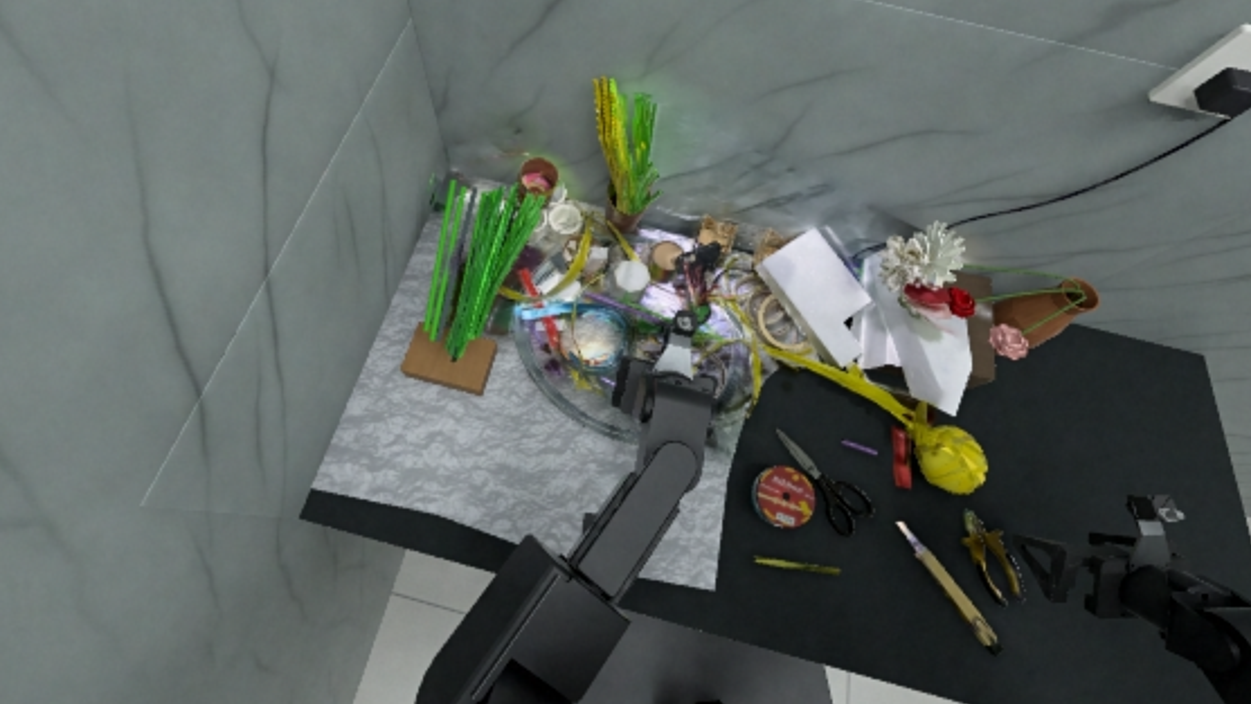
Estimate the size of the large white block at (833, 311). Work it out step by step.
Real size ≈ 19.0 cm
Opposite edges: (785, 247), (862, 350)
Size in the image = √((862 - 785)² + (350 - 247)²) = 129 px
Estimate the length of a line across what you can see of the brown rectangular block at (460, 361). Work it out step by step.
Real size ≈ 12.2 cm
Opposite edges: (409, 348), (490, 369)
Size in the image = √((490 - 409)² + (369 - 348)²) = 84 px
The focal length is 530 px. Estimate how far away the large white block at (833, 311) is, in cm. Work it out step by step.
Depth = focal length · real size / size in the image = 530 · 19.0 / 129 = 78.1 cm
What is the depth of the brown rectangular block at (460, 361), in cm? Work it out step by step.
Depth = focal length · real size / size in the image = 530 · 12.2 / 84 = 77.0 cm
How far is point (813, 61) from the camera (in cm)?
58.6
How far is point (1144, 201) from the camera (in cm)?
64.2
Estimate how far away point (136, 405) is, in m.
0.398
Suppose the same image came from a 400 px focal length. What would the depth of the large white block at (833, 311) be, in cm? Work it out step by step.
Depth = focal length · real size / size in the image = 400 · 19.0 / 129 = 58.9 cm
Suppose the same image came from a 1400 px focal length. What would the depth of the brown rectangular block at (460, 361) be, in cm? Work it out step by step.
Depth = focal length · real size / size in the image = 1400 · 12.2 / 84 = 203.3 cm
